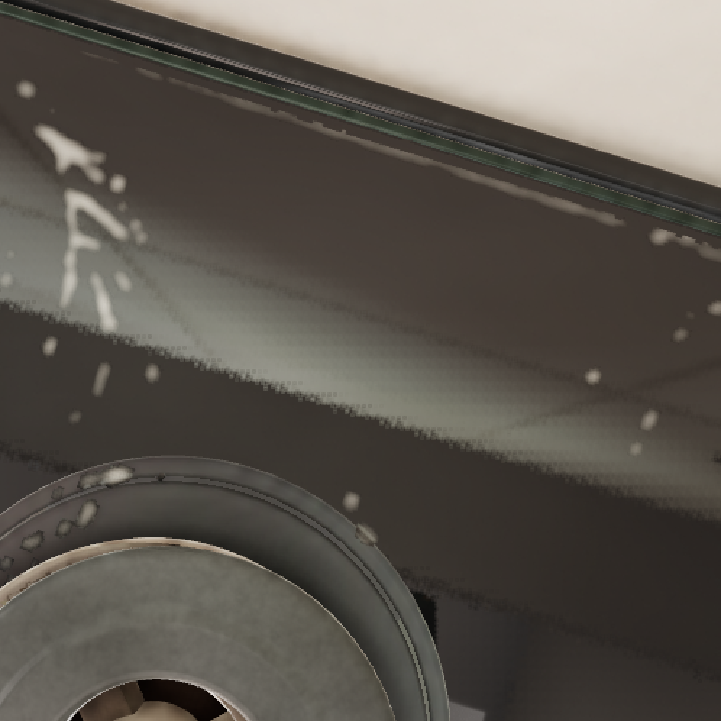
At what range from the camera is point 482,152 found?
0.196m

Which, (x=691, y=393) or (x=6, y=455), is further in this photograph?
(x=691, y=393)

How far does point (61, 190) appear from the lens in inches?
7.12

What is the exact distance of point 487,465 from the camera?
165mm

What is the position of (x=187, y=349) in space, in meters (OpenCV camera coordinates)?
(-0.064, 0.001, 0.168)

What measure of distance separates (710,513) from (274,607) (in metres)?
0.155

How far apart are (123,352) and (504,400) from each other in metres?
0.137

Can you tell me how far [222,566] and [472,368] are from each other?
0.358 ft

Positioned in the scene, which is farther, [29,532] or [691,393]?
[691,393]

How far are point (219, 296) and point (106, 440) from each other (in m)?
0.066

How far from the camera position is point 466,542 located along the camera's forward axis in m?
0.156

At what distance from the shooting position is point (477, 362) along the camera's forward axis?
17.5 cm

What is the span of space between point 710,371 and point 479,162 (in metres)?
0.112

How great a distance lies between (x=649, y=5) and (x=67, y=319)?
0.201 metres

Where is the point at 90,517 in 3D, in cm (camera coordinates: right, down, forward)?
(-9.1, 5.5, 13.9)

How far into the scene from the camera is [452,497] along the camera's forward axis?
160 millimetres

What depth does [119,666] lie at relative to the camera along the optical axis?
0.346 ft

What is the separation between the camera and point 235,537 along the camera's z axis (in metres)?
0.141

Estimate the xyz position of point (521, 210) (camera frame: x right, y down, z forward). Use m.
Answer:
(0.056, -0.046, 0.193)

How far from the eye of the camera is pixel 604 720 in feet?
0.466
